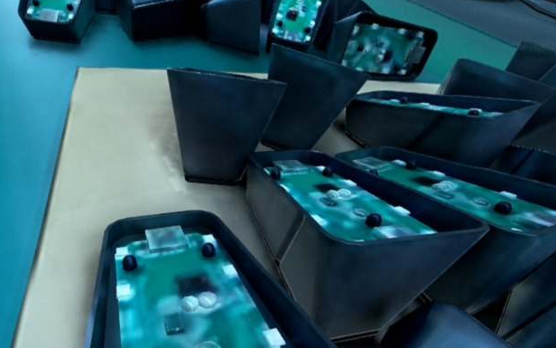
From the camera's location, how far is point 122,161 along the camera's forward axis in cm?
12.2

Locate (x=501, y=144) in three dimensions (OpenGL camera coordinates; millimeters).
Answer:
(86, 10, -155)

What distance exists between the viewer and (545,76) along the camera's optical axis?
0.215 m

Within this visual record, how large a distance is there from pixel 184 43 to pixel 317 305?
219 millimetres

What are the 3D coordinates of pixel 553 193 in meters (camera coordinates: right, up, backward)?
(0.079, -0.008, -0.117)

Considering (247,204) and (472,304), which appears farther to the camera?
(247,204)

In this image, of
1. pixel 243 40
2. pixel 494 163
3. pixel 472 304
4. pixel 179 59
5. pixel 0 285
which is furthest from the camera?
pixel 243 40

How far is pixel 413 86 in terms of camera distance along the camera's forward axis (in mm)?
267

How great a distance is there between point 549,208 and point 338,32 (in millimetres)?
183

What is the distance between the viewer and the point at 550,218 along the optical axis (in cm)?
10.1

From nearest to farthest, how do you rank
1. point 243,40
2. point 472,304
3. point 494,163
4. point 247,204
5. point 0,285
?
1. point 0,285
2. point 472,304
3. point 247,204
4. point 494,163
5. point 243,40

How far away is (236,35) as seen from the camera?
237 mm

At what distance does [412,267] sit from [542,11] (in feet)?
2.431

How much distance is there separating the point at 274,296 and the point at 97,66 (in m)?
0.186

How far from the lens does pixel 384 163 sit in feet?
0.463

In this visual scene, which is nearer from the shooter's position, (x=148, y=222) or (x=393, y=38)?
(x=148, y=222)

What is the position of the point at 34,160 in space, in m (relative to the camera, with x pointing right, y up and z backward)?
(-0.104, 0.006, -0.111)

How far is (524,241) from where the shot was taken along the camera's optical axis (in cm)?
8.7

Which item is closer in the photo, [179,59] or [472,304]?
[472,304]

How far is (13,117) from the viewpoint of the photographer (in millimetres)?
125

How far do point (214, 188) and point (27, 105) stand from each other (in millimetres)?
108

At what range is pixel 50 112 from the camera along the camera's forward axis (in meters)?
0.136

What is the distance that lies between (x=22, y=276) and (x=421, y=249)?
0.110 m
